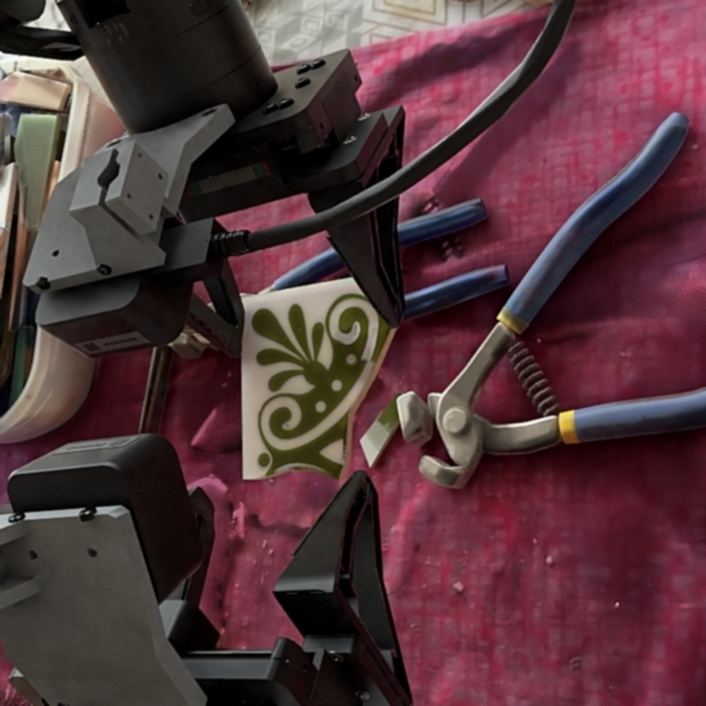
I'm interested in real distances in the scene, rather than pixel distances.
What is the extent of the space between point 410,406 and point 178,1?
0.687ft

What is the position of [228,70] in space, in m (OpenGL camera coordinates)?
(-0.042, 0.094, -0.283)

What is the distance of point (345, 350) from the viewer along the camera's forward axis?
35.4 centimetres

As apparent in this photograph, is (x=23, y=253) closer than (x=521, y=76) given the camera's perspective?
No

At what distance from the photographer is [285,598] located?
0.815ft

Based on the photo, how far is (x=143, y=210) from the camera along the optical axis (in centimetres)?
22.4

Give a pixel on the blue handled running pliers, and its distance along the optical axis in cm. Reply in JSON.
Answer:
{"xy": [439, 292], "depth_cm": 41.7}

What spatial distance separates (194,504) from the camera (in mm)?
342

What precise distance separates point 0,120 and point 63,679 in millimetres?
391

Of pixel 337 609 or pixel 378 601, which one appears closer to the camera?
pixel 337 609

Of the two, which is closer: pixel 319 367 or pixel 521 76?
pixel 521 76

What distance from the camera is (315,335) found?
362mm

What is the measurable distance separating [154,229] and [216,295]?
147 mm

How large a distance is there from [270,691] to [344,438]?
130 mm

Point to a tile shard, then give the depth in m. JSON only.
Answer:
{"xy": [375, 440], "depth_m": 0.427}

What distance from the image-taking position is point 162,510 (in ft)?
0.730

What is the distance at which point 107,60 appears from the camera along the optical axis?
0.912 ft

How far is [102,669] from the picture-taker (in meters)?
0.226

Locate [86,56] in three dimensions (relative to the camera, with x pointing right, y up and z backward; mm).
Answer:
(-90, 100, -286)
